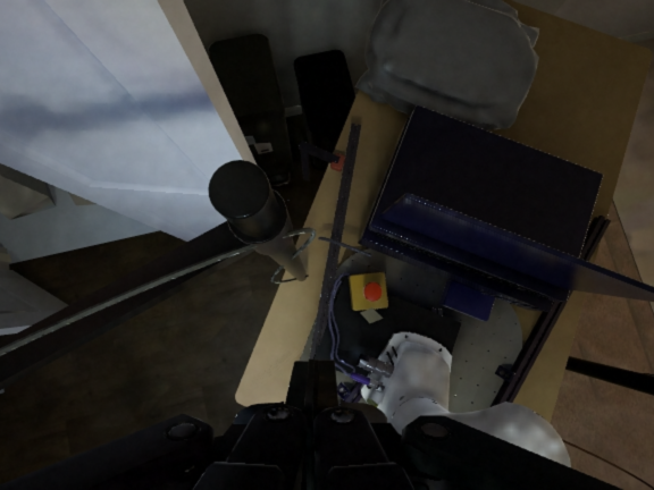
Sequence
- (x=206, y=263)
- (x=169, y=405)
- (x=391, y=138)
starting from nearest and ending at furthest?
(x=206, y=263), (x=391, y=138), (x=169, y=405)

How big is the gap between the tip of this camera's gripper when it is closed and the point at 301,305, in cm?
71.3

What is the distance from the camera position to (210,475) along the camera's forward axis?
0.162ft

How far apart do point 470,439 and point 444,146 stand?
75.7 cm

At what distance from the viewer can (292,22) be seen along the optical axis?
123.7cm

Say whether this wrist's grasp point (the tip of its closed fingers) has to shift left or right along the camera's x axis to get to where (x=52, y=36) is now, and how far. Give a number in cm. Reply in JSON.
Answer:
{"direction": "left", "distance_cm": 23.3}

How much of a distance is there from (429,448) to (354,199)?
81.6cm

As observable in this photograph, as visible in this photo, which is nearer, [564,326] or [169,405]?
[564,326]

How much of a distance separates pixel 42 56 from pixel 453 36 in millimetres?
803

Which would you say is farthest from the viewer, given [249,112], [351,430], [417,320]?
[249,112]

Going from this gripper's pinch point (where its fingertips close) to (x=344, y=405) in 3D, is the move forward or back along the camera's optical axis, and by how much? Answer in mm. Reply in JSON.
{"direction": "back", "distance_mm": 28}

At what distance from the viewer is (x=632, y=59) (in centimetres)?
94.1

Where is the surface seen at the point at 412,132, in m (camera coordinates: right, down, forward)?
(0.180, -0.240, 0.750)

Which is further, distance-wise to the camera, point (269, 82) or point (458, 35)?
point (269, 82)

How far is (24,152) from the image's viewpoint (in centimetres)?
57.5

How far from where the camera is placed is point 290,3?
1159 mm

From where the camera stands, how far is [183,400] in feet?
5.33

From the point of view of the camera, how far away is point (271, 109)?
117.4 cm

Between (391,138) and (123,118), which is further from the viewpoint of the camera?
(391,138)

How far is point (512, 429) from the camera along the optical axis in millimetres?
414

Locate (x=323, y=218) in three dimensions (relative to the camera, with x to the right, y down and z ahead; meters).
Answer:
(-0.011, -0.065, 0.855)

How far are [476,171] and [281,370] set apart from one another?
60.7 centimetres

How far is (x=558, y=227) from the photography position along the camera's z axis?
2.400ft

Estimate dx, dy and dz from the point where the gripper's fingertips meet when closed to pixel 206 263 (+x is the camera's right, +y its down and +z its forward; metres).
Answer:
(-0.064, -0.038, 0.078)

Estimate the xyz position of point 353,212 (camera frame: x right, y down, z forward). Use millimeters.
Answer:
(64, -79, 859)

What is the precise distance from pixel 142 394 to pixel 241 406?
1.512ft

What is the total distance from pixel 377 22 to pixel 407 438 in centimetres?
95.0
